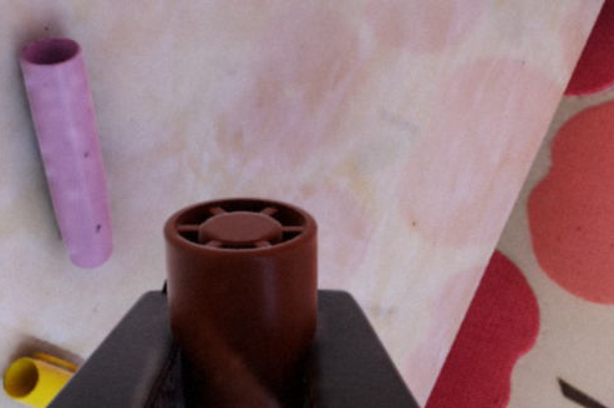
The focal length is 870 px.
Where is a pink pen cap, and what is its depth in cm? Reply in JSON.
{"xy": [65, 132], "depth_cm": 19.1}
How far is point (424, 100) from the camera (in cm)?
41.9
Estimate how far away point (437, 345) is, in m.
0.62
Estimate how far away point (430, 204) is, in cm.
48.6
